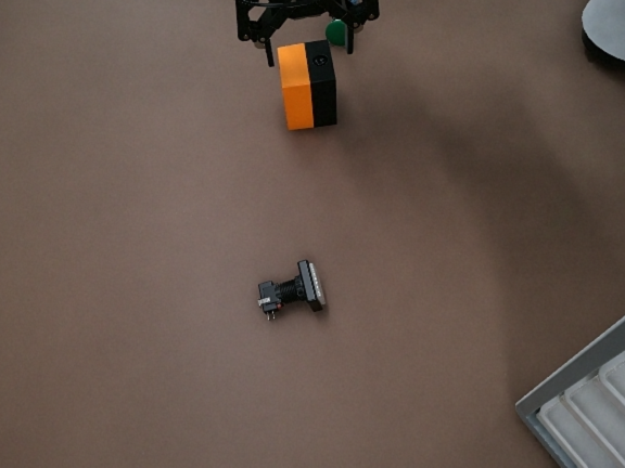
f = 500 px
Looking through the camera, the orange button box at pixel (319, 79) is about 583 millimetres away.
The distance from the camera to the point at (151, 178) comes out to 629 millimetres.
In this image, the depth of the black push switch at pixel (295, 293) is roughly 516 millimetres.
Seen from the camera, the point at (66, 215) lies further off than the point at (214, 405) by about 119 millimetres.
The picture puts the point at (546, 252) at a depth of 549 millimetres.
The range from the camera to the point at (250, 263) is 563 millimetres.
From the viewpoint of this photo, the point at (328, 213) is 588 millimetres away.
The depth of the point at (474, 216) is 576 millimetres.
